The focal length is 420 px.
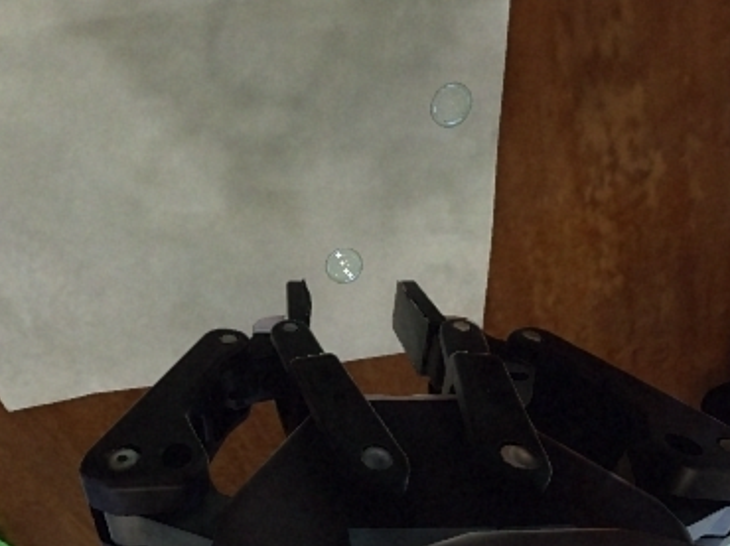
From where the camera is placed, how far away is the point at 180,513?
0.229 ft

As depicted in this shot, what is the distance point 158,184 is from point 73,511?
239 mm

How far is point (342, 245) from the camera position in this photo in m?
0.214

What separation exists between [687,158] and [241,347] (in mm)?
236

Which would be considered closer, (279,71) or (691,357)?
(279,71)

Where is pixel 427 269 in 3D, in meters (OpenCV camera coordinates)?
(0.026, 0.000, 0.230)

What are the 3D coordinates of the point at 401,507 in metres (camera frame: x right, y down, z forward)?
(0.005, 0.042, 0.073)

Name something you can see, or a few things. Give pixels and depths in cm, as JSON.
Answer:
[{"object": "clear round pebble", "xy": [446, 107], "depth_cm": 19.6}]

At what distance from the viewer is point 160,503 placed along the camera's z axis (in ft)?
0.222

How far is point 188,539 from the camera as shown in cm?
6.8

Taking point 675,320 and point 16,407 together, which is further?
point 675,320

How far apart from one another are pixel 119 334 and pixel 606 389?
0.693ft

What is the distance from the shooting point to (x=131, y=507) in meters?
0.066

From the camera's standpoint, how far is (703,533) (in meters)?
0.097

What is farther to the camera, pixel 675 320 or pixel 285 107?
pixel 675 320

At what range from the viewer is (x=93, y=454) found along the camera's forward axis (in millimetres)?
68

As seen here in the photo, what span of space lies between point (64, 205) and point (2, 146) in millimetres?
34

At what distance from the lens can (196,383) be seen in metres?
0.092
